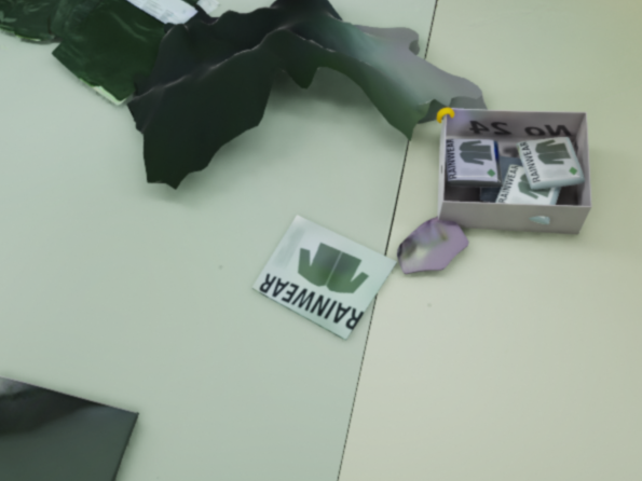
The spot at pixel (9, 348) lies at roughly 2.33 m from the camera.
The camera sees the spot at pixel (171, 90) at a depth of 2.59 m.
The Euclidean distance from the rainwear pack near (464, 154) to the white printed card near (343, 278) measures 0.41 m.
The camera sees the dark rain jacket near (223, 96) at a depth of 2.57 m.
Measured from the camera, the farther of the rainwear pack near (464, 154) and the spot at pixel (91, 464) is the rainwear pack near (464, 154).
